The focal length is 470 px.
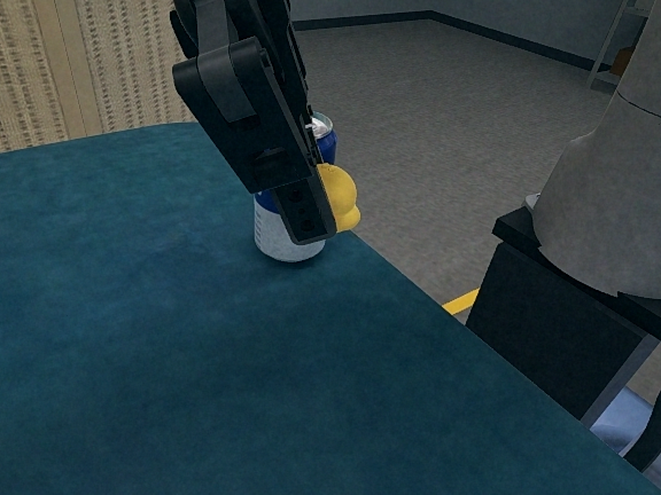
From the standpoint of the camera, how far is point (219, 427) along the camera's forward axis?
27.9 centimetres

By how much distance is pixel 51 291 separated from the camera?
0.350 metres

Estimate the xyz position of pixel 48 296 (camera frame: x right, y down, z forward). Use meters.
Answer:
(-0.215, 0.037, 0.347)

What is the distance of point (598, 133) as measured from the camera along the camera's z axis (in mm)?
391

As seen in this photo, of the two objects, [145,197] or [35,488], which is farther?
[145,197]

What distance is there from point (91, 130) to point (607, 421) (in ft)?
3.747

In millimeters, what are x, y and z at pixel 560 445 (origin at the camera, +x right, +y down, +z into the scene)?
(142, 123, 295)

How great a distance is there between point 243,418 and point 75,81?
2.872 ft

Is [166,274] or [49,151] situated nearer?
[166,274]

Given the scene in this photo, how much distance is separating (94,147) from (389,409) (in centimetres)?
44.9

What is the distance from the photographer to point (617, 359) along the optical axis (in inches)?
15.80

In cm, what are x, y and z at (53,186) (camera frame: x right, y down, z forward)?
(-28.2, -6.2, 46.3)

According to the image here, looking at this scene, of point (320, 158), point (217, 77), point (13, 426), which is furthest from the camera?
point (13, 426)

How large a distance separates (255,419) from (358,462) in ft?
0.219

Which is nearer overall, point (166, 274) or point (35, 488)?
point (35, 488)

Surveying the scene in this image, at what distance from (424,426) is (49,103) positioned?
930 mm

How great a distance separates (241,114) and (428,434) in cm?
23.6

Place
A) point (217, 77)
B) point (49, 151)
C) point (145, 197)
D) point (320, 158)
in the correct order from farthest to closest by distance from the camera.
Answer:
point (49, 151), point (145, 197), point (320, 158), point (217, 77)

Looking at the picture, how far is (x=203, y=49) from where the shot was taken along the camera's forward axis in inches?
5.03

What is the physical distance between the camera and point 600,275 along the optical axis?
1.300ft

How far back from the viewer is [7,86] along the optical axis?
0.816 metres

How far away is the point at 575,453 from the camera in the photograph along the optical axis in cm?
29.2

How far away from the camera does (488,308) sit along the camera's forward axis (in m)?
0.498
